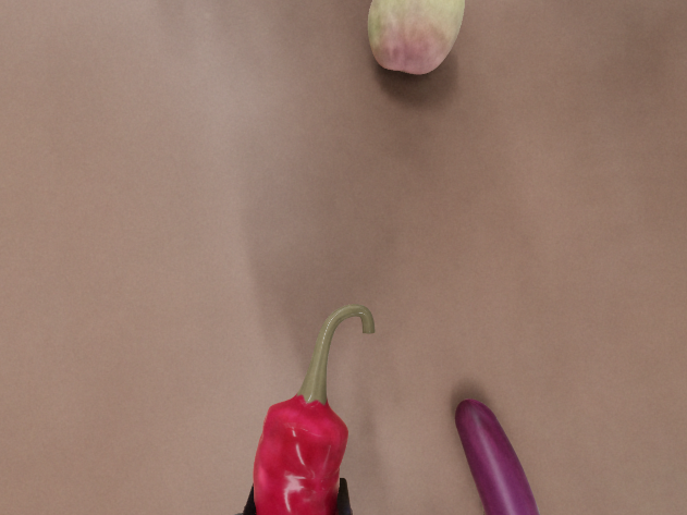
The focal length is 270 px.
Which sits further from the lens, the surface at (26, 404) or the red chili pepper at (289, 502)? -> The surface at (26, 404)
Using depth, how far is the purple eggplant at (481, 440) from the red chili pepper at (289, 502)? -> 0.175 m
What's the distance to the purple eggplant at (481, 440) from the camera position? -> 0.222 m
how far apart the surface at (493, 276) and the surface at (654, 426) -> 0.187 m
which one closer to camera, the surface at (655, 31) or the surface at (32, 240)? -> The surface at (32, 240)
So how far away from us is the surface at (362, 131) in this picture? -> 0.280 m
